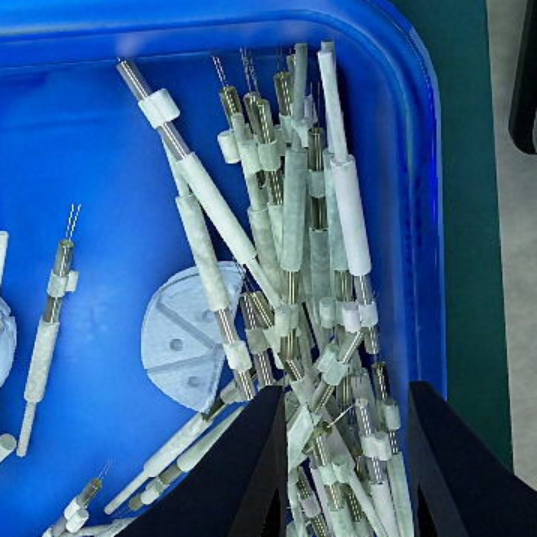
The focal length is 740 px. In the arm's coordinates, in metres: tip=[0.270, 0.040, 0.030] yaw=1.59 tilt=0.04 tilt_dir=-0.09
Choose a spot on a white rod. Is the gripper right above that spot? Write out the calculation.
White rod: at (42, 351)
Spot straight below the gripper: (344, 264)
Gap right in the picture ≈ -0.075 m
Gap up in the picture ≈ -0.032 m
Picture right, in the arm's axes = (cos(yaw), sin(yaw)) = (cos(1.59), sin(1.59)) = (-0.019, 1.000)
Picture up, in the arm's axes = (-sin(yaw), cos(yaw)) = (-1.000, -0.019)
Move = gap right * picture right + gap up * picture up = -0.075 * (-0.019, 1.000) + (-0.032) * (-1.000, -0.019) = (0.033, -0.074) m
Goal = tip + move = (0.270, 0.040) + (0.033, -0.074) = (0.303, -0.034) m
Distance to move = sqrt(0.033^2 + (-0.074)^2) = 0.081 m
Lined up (within 0.02 m)? 0.081 >= 0.02, so no
